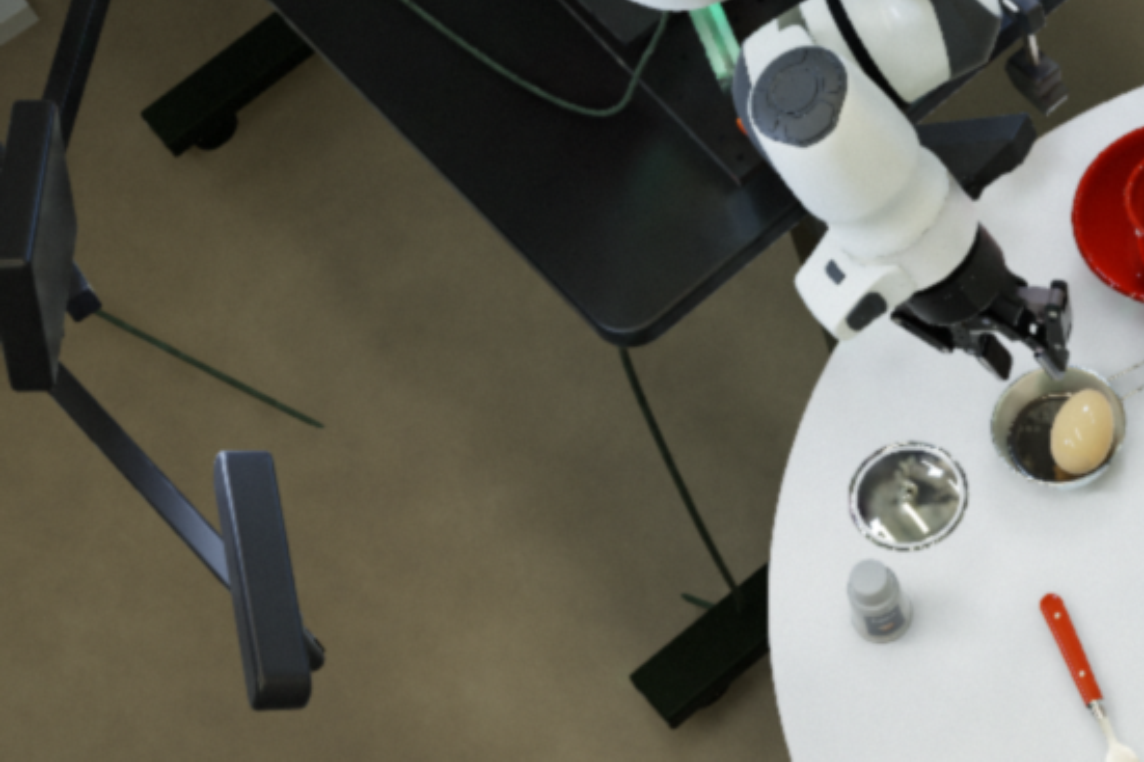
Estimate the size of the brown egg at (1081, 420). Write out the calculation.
Actual span ~ 6.2 cm
Edges: (1081, 390), (1081, 473)
Span in the image = 473 - 390 = 83 px
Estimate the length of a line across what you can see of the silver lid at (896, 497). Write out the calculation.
Actual span ~ 7.6 cm
Edges: (858, 497), (958, 497)
Span in the image = 958 - 858 = 100 px
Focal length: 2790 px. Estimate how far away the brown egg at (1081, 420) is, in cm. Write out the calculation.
Depth = focal length * actual span / span in the image = 2790 * 6.2 / 83 = 208.4 cm
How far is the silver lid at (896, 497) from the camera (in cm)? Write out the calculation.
Depth = focal length * actual span / span in the image = 2790 * 7.6 / 100 = 212.0 cm
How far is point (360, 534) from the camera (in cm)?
300.8
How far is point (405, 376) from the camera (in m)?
3.09
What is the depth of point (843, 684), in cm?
203.9
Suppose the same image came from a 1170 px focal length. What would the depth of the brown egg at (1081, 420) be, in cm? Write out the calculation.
Depth = focal length * actual span / span in the image = 1170 * 6.2 / 83 = 87.4 cm
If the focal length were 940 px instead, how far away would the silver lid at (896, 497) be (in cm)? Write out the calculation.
Depth = focal length * actual span / span in the image = 940 * 7.6 / 100 = 71.4 cm
